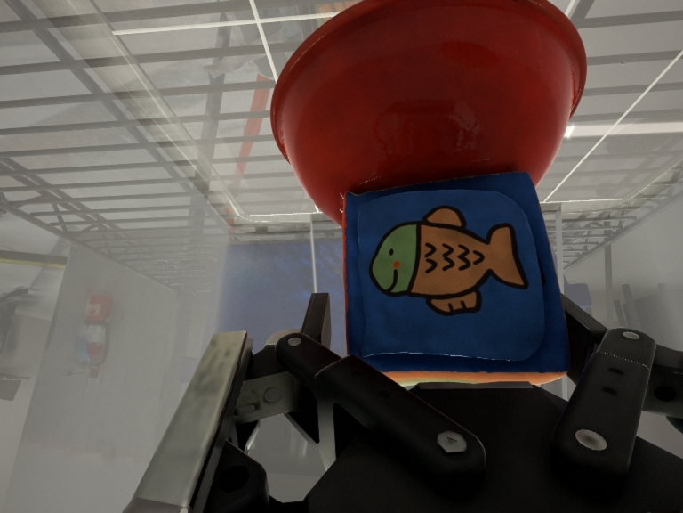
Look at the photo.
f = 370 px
Camera-to-spot at pixel (x=345, y=10) range?
Maybe 13.8 cm.
Camera-to-spot at pixel (x=310, y=92) range?
Maybe 15.5 cm.
Camera-to-spot at pixel (x=549, y=298) range?
Maybe 12.8 cm.
